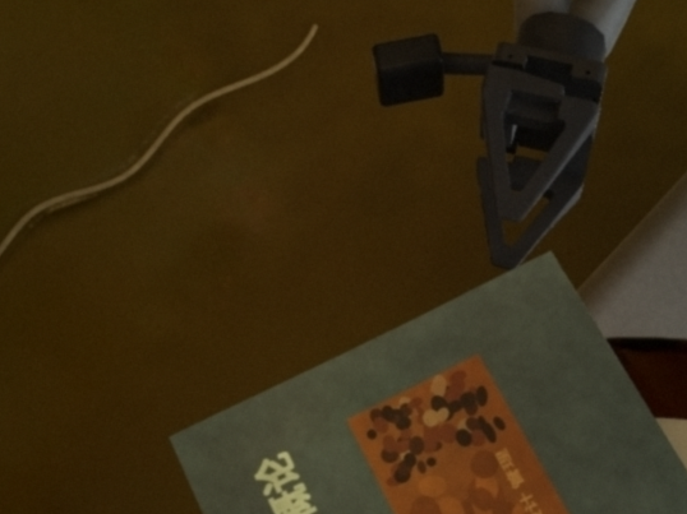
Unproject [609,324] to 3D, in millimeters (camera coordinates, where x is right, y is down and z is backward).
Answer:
(227, 58, -1008)

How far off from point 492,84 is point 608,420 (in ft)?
0.650

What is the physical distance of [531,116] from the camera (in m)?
0.671

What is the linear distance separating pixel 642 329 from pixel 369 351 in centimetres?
43.6

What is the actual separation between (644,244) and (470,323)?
0.449 metres

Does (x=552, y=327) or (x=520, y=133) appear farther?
(x=520, y=133)

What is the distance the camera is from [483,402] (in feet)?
2.049

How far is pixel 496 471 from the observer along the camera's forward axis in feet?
1.999

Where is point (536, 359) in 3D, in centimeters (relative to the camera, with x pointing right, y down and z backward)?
(10.3, 5.5, -63.2)

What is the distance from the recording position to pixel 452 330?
25.26 inches

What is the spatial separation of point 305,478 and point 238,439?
42mm

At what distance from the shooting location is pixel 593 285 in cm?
103.8

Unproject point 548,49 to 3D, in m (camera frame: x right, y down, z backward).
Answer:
(0.122, -0.124, -0.709)

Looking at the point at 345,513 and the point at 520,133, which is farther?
the point at 520,133

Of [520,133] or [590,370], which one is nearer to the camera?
[590,370]

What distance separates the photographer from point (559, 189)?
737 millimetres

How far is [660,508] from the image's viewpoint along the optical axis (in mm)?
596

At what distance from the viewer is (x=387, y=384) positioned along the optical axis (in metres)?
0.632

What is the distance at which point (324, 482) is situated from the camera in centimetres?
61.3

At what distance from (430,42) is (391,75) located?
0.032 meters

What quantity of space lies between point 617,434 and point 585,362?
4.2cm
